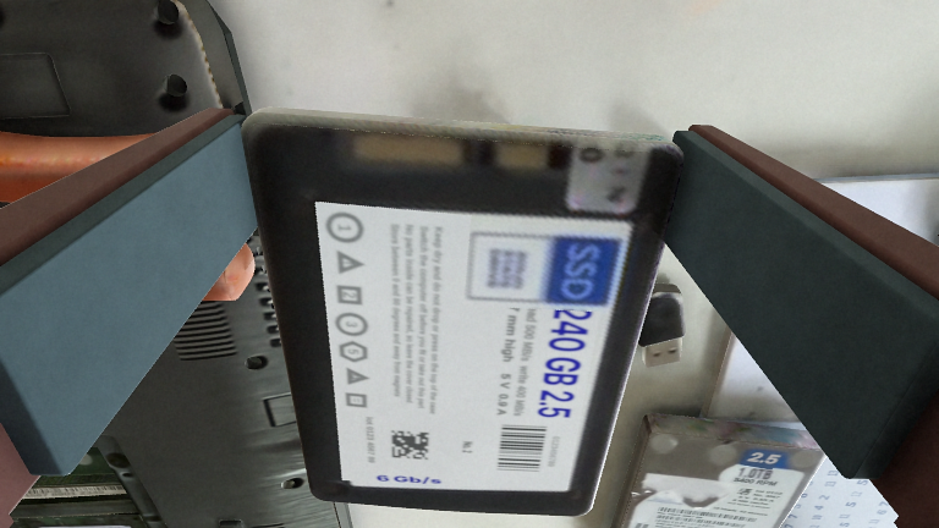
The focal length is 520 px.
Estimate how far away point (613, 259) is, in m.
0.098
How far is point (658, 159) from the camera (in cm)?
8.9
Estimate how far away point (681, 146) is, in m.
0.090
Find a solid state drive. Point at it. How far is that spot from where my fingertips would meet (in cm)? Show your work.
Where the fingertips would meet: at (462, 153), depth ~ 10.7 cm
Solid state drive: at (470, 399), depth ~ 11.6 cm
Ahead = object depth - fingertip depth = 11.6 - 10.7 = 0.9 cm
Right of the fingertips ~ 0.2 cm
Down from the fingertips ~ 5.3 cm
Distance = sqrt(ahead**2 + right**2 + down**2) = sqrt(0.9**2 + 0.2**2 + 5.3**2) = 5.4 cm
